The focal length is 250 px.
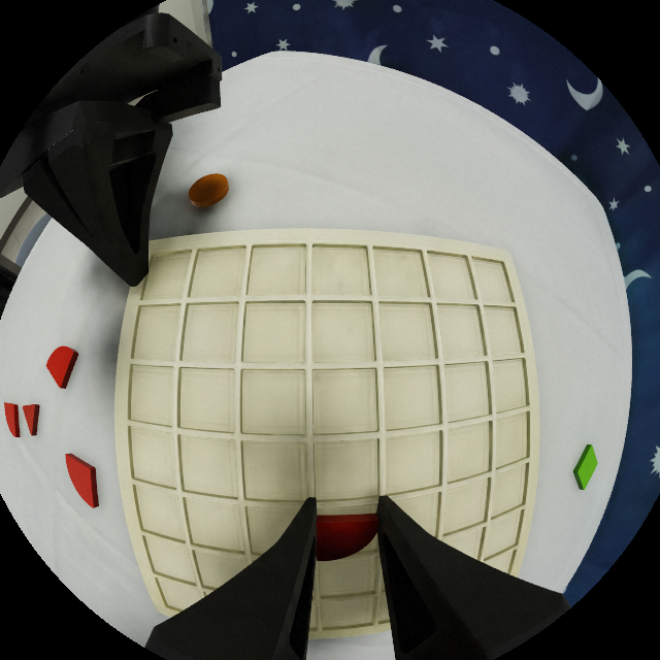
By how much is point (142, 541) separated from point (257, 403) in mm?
103

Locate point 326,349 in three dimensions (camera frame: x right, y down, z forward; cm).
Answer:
(-0.2, 0.8, 10.6)

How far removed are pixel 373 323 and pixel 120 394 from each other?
4.92 inches

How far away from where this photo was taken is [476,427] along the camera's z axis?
10.1cm

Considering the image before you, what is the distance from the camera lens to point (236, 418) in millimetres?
93

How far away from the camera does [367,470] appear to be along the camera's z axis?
0.307 ft

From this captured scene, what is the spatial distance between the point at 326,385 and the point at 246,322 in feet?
0.143

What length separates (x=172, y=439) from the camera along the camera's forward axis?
87 mm

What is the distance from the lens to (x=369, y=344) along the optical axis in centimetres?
10.8

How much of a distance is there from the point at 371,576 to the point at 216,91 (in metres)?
0.231

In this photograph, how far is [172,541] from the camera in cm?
7.3

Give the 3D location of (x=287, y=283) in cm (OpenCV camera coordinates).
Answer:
(-1.9, -2.1, 11.3)

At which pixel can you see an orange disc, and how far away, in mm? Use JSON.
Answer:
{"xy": [198, 196], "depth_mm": 121}

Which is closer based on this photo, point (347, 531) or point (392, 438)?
point (347, 531)

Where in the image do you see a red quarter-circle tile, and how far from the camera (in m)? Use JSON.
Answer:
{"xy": [330, 542], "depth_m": 0.077}

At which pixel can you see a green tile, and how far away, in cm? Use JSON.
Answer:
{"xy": [581, 468], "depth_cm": 9.3}

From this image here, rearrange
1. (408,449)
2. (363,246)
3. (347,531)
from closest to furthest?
(347,531) < (408,449) < (363,246)

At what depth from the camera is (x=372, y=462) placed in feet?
0.311

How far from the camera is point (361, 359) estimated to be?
0.348 feet

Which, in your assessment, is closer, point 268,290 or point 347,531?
point 347,531
